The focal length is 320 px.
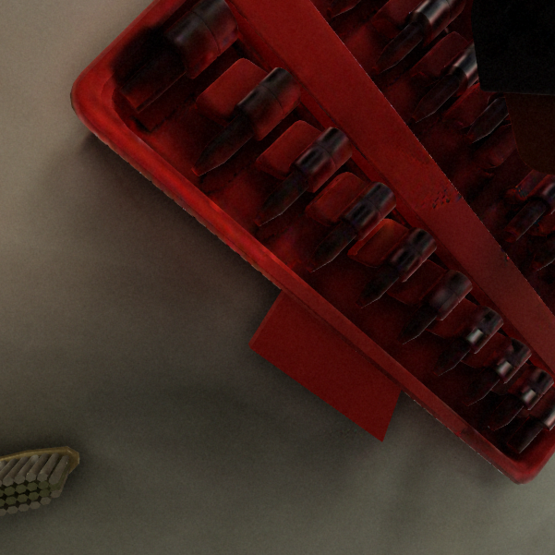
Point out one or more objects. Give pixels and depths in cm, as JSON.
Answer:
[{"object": "bit socket", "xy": [334, 150], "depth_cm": 9.8}]

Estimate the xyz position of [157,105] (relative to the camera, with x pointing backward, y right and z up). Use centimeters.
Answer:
(-9.6, -3.6, 5.1)

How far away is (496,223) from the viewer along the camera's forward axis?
0.138m

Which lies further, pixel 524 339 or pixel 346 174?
pixel 524 339

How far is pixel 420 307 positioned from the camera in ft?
0.407

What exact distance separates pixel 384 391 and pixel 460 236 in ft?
0.219

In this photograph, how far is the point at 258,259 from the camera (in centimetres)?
9.9

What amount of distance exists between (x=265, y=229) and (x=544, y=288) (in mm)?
140

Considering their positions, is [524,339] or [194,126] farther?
[524,339]

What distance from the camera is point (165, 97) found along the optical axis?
0.096 m

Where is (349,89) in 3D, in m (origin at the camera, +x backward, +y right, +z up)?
(-0.103, 0.023, 0.060)

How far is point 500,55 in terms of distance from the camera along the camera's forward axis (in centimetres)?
6.6

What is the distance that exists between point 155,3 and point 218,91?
0.94 inches

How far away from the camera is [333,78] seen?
3.97 inches

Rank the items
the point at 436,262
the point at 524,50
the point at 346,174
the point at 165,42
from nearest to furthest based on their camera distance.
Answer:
the point at 524,50 < the point at 165,42 < the point at 346,174 < the point at 436,262

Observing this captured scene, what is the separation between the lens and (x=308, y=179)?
98 mm

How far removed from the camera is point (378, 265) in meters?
0.118

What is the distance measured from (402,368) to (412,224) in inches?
2.20
